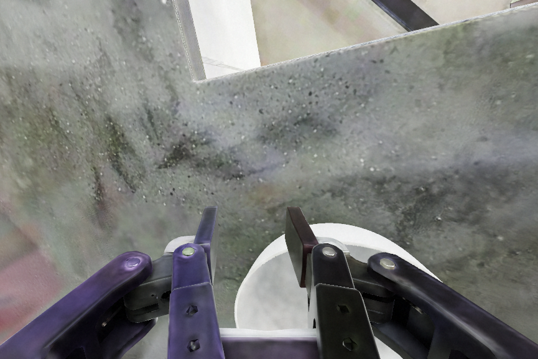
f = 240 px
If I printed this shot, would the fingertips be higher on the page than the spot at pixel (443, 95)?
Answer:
Nope
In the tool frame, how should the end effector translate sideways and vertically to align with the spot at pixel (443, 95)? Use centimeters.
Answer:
Right: 15cm, then up: 7cm
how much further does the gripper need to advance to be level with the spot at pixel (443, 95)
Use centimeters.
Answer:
7cm
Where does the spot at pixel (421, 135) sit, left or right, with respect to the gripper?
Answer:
Right
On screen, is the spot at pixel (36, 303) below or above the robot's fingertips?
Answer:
Below
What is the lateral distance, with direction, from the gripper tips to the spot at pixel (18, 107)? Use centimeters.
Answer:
Left: 26cm
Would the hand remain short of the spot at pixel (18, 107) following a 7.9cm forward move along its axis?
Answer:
Yep
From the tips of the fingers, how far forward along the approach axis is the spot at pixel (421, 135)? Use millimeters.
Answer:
73mm
